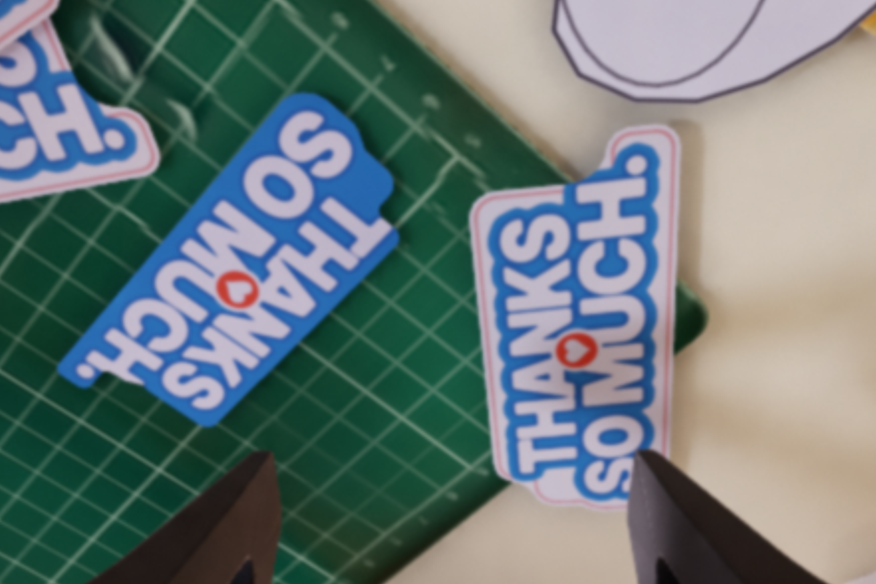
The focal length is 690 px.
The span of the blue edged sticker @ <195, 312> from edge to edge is three centimetres.
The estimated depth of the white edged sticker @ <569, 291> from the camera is thirteen centimetres.
